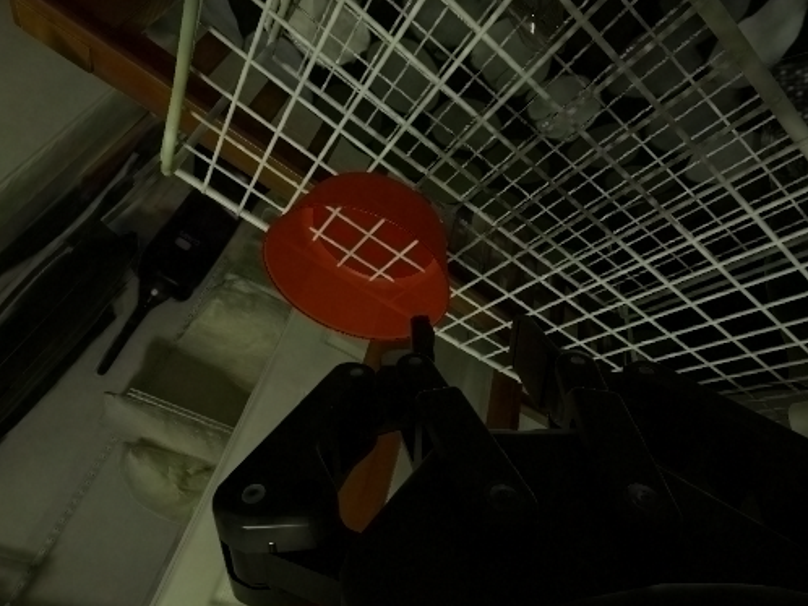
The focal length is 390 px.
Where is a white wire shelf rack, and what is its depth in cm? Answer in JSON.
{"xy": [286, 4], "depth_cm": 32.2}
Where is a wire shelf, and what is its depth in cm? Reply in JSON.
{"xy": [726, 34], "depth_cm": 14.6}
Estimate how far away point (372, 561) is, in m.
0.07
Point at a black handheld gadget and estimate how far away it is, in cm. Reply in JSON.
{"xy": [177, 264], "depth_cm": 169.4}
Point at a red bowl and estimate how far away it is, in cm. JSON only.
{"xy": [322, 293], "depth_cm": 29.1}
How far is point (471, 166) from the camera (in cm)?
67.0
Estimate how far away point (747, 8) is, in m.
0.37
